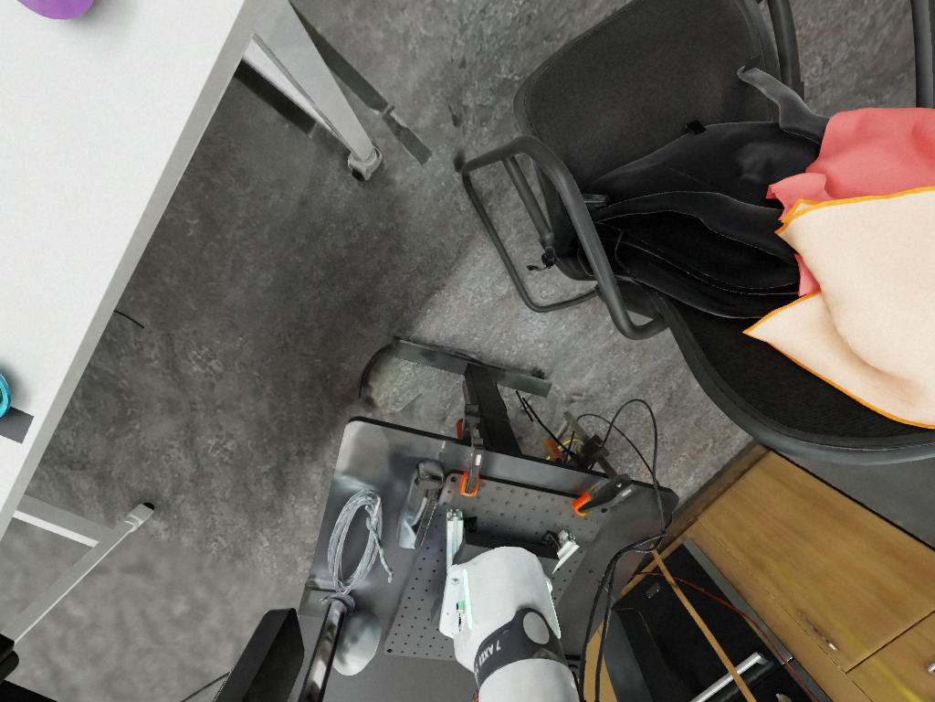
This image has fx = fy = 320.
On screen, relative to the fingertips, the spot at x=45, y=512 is higher.
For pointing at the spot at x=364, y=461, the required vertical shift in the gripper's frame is down.
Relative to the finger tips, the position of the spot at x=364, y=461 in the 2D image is higher.
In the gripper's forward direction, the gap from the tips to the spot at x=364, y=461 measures 34.8 centimeters.
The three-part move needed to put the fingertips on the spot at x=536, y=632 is 9.3 centimeters to the right, 36.6 centimeters down and 20.9 centimeters forward.
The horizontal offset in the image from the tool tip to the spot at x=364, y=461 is 15.6 centimeters to the left.
